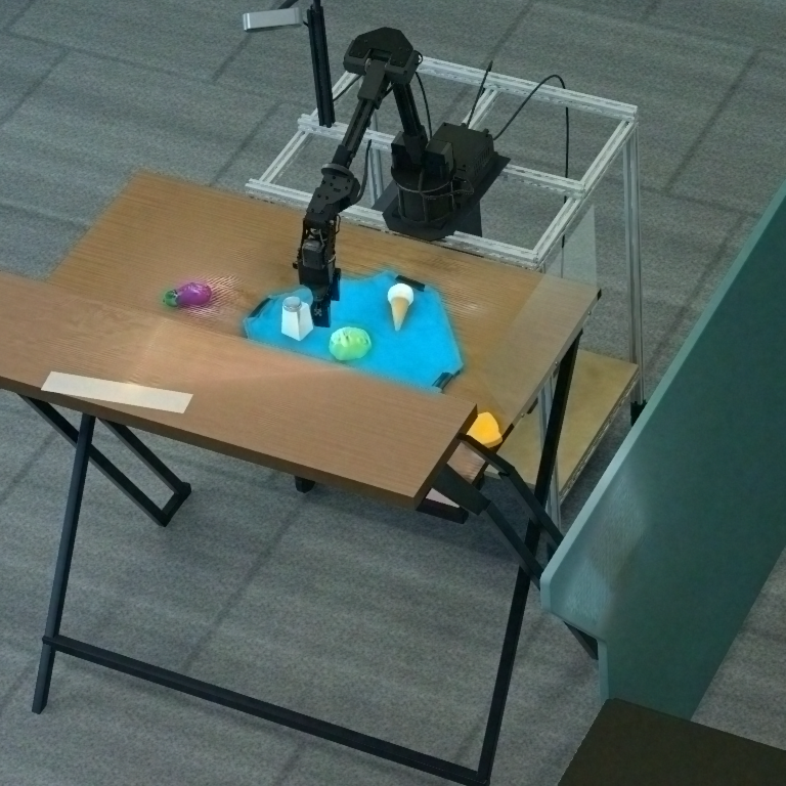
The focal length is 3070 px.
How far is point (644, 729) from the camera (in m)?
3.982
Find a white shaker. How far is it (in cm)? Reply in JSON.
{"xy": [299, 328], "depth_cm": 454.5}
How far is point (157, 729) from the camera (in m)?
4.981
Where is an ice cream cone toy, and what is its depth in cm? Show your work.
Location: (399, 296)
Edges: (400, 283), (400, 327)
Size in pixels = 327 − 283 = 44 px
Physical size ≈ 6.7 cm
Depth = focal length × physical size / size in pixels = 3070 × 6.7 / 44 = 467.5 cm
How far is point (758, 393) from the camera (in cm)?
473.3
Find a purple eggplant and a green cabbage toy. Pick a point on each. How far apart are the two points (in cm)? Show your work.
Purple eggplant: pixel (178, 296), depth ≈ 462.7 cm
Green cabbage toy: pixel (342, 346), depth ≈ 451.2 cm
Gap across the image ≈ 26.0 cm
Depth gap = 462.7 − 451.2 = 11.5 cm
Straight-line distance = √(gap across the image² + depth gap²) = √(26.0² + 11.5²) = 28.4 cm
